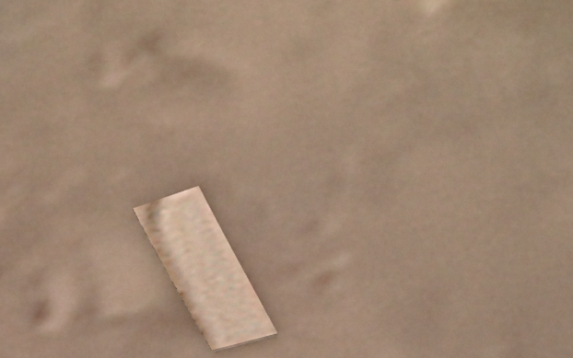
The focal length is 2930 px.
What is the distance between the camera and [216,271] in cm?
102.4

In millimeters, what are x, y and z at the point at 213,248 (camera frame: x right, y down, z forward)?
(-26, 24, 1029)

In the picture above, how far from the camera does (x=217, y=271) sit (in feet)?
3.360

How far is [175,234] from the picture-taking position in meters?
1.033

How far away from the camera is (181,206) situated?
1040mm

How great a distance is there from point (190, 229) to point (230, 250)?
17 mm

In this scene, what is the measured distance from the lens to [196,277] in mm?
1023

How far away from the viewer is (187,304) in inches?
40.05

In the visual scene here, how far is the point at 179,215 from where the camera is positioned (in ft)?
3.404

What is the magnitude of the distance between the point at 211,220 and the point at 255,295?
0.035 m

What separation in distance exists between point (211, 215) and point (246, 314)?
43 millimetres

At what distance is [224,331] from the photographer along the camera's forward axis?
1010mm

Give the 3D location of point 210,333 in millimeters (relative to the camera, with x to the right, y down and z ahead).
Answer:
(-26, 53, 1010)

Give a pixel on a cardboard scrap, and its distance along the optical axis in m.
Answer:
(188,213), 1.038 m
